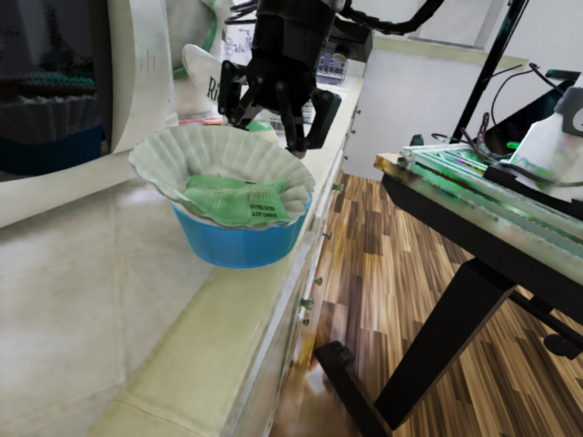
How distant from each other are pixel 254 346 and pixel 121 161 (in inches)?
8.82

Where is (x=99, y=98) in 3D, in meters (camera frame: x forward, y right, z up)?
(0.235, -0.165, 0.104)

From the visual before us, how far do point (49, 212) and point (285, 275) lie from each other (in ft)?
0.737

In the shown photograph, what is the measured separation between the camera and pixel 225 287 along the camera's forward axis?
0.201 meters

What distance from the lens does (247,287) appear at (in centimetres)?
20.4

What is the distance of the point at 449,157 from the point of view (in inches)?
22.91

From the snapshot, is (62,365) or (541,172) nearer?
(62,365)

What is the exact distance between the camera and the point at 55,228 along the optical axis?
9.15 inches

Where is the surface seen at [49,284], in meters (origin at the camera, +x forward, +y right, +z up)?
(0.185, -0.165, -0.045)

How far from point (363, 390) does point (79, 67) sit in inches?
47.83

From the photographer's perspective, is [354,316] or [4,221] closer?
[4,221]

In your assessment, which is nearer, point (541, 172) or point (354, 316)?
point (541, 172)

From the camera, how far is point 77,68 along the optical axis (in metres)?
0.213

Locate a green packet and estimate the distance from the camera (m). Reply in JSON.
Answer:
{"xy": [260, 204], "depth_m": 0.189}

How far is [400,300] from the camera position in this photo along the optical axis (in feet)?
4.797

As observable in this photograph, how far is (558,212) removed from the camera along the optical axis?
0.405 metres

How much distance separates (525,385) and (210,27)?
1.679 meters

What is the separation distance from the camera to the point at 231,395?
0.144 meters
